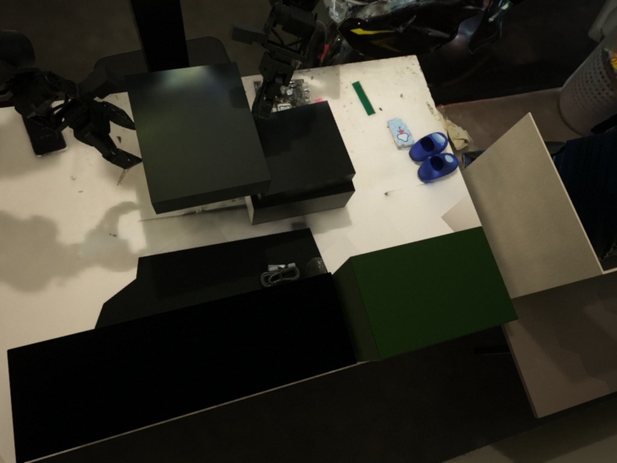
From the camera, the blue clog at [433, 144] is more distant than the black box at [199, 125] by 0.435 m.
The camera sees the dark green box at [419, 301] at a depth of 0.827 m.
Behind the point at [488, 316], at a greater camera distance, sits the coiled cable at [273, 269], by 0.377 m.
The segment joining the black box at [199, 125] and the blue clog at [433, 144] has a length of 0.802 m.
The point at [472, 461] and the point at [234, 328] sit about 1.437 m from each other.
